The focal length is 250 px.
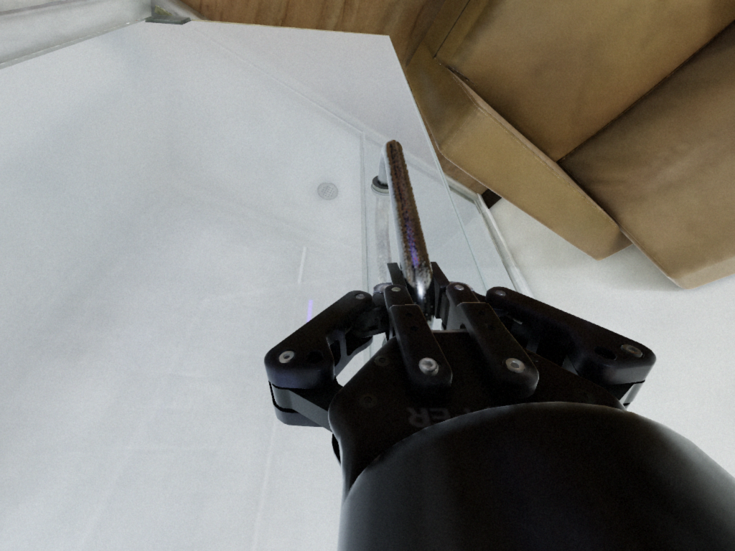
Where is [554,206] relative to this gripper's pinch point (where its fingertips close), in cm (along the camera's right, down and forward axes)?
(43.6, -17.0, 45.0)

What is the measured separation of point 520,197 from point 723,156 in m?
0.415

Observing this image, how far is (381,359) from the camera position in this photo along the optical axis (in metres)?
0.086

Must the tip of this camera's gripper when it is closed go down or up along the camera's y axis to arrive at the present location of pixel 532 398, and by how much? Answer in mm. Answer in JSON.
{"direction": "down", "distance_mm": 35}

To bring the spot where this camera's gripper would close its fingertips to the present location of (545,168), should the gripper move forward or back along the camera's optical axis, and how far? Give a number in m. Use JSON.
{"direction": "forward", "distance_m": 0.371}

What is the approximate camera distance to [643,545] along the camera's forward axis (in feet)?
0.080

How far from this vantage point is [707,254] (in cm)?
57.1

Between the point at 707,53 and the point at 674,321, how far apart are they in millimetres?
648

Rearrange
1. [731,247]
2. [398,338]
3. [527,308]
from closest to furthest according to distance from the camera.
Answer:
[398,338] < [527,308] < [731,247]

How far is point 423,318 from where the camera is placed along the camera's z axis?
0.094 meters

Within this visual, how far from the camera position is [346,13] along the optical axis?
854 millimetres

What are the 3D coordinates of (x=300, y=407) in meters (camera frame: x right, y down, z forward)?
(-0.022, 0.043, 0.082)

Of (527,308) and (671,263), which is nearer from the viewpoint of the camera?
(527,308)

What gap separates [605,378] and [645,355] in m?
0.016

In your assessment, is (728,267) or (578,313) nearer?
(728,267)

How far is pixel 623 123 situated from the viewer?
692 millimetres

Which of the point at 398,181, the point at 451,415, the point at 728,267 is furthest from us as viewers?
the point at 728,267

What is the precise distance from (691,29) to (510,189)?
51.0 cm

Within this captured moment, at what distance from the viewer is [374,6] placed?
0.843m

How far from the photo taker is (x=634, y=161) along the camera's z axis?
2.164 ft

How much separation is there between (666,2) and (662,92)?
0.684 feet

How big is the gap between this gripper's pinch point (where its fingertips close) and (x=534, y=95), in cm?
76.2

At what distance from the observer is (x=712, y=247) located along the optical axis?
565mm

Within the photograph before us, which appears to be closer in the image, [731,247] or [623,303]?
[731,247]

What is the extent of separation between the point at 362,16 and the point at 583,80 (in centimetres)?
72.8

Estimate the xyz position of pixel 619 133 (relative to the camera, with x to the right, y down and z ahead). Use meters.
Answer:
(0.700, -0.394, 0.696)

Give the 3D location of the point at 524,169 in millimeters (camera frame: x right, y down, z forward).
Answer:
(340, -230, 543)
